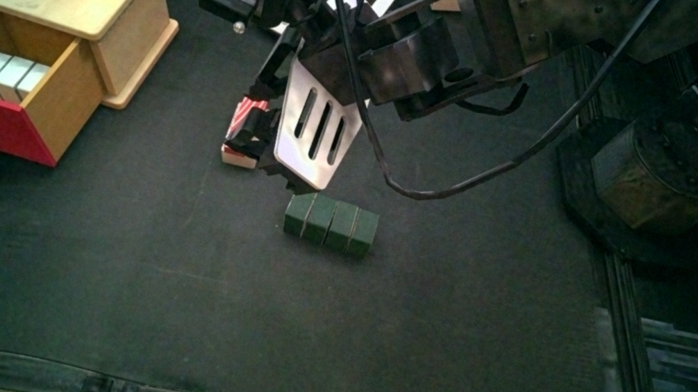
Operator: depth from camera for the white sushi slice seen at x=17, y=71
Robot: 489 millimetres
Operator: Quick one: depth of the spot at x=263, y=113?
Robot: 326 millimetres
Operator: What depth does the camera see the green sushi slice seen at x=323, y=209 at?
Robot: 489 millimetres
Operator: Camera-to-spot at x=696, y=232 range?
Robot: 572 millimetres
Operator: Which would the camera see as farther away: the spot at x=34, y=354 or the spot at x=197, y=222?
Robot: the spot at x=197, y=222
